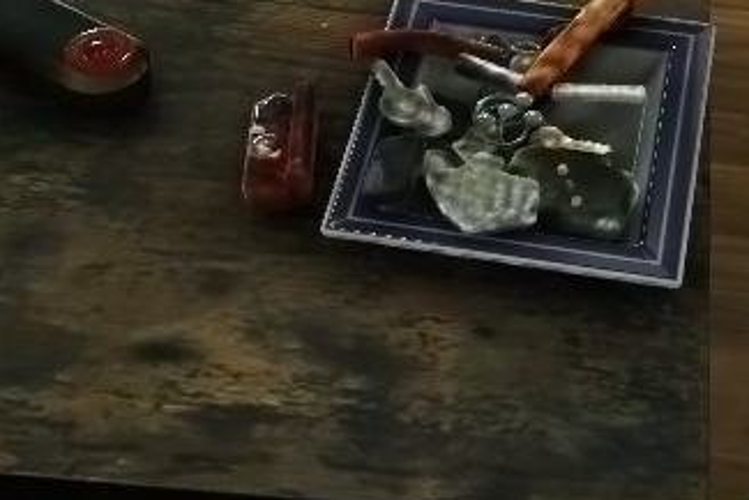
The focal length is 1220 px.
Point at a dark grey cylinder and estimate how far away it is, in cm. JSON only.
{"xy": [86, 74], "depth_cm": 50.4}
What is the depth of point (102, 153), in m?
0.510
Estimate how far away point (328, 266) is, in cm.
47.8
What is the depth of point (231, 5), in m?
0.573
